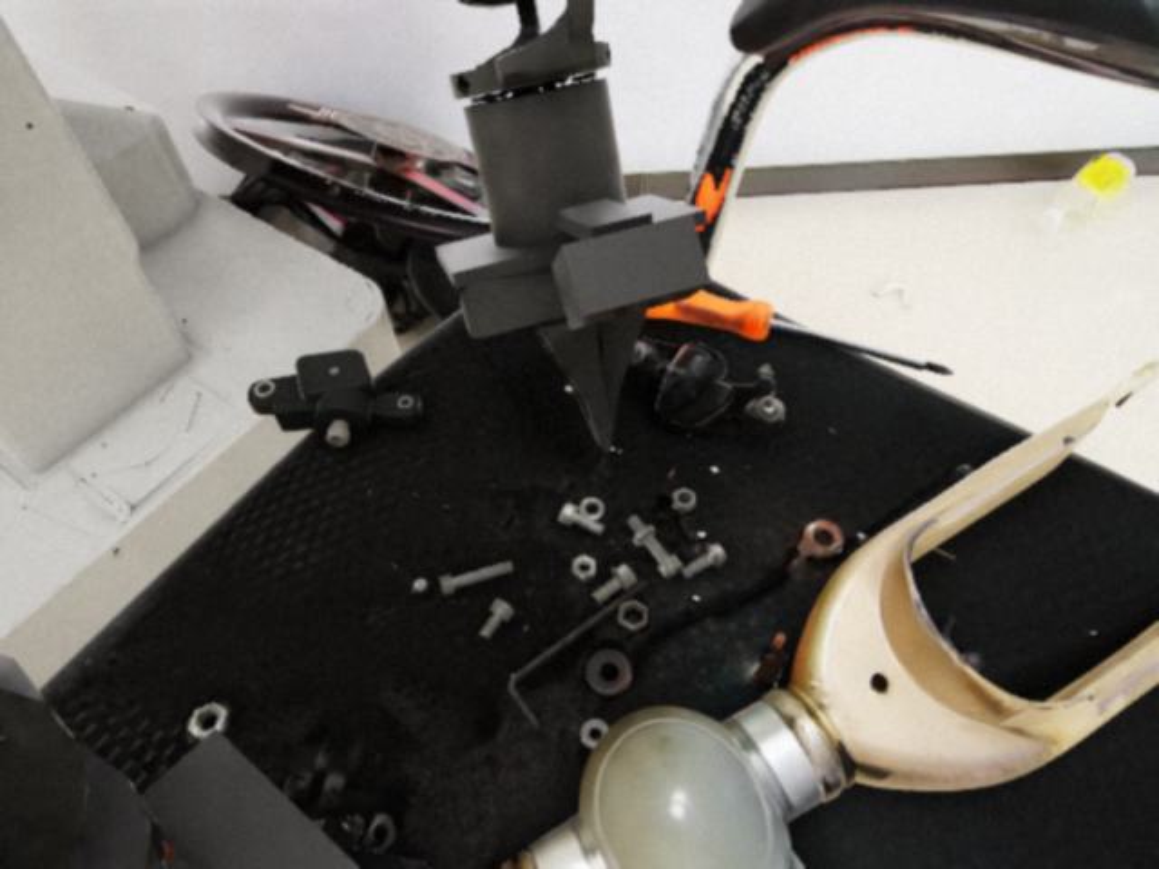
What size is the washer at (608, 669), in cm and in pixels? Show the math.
Actual size ≈ 1.9 cm
Edge pixels: (608, 650), (608, 697)
Size in the image = 697 - 650 = 47 px
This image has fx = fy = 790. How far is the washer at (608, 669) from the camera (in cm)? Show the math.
Distance = focal length * actual size / size in the image = 790 * 1.9 / 47 = 31.9 cm
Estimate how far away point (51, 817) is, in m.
0.082
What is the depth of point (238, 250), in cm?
82.8
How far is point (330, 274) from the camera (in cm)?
80.2
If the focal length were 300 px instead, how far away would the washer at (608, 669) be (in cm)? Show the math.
Distance = focal length * actual size / size in the image = 300 * 1.9 / 47 = 12.1 cm
